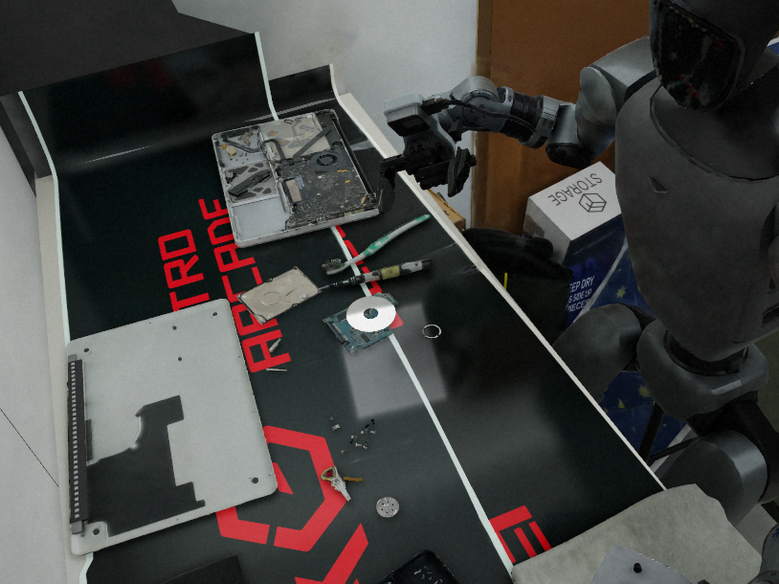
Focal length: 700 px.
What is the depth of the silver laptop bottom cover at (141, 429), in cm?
80.2
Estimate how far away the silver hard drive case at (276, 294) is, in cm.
100.9
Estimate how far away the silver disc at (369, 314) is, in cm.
91.4
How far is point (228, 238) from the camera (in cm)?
106.7
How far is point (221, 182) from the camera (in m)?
1.149
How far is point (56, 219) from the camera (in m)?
1.146
